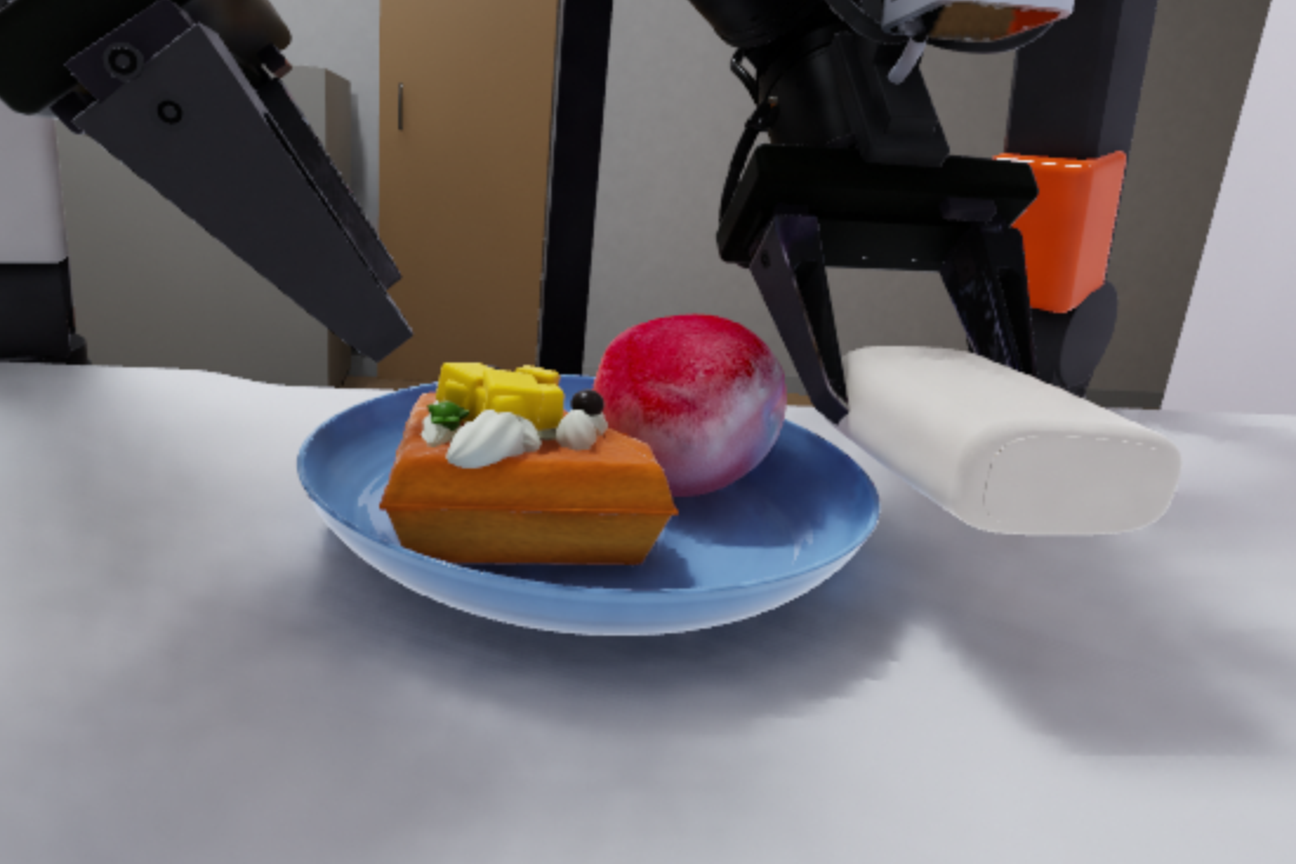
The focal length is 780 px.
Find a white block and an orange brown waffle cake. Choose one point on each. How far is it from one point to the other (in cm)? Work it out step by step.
White block: pixel (955, 415), depth: about 20.1 cm
Orange brown waffle cake: pixel (463, 493), depth: about 23.1 cm
Difference across the image: about 13.4 cm
Depth difference = 23.1 - 20.1 = 3.0 cm
Straight-line distance = sqrt(difference across the image^2 + depth difference^2) = sqrt(13.4^2 + 3.0^2) = 13.7 cm
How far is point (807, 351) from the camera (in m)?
0.257
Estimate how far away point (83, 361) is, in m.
0.478
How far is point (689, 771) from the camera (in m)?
0.173
